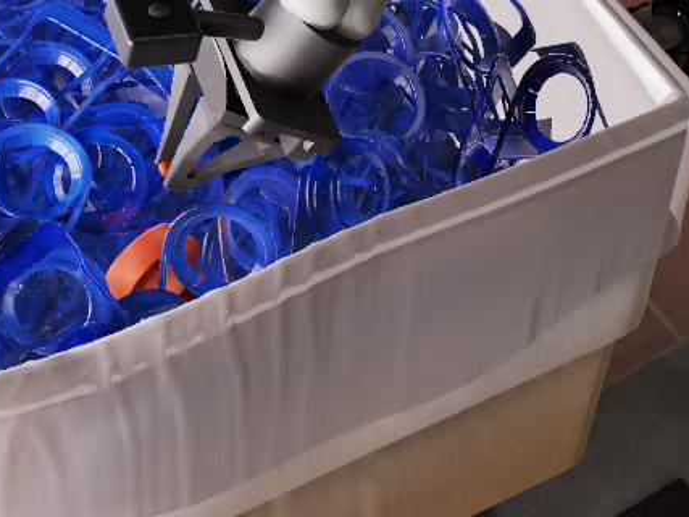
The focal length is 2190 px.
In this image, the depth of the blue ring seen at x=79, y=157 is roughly 4 feet.
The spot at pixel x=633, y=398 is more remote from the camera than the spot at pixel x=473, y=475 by 2 feet.
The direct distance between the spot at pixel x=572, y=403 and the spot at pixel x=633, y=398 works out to 2 feet.
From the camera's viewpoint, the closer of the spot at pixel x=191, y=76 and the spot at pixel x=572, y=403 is the spot at pixel x=191, y=76.
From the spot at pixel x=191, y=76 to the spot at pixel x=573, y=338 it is 1 foot.
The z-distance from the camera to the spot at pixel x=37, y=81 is 4 feet.
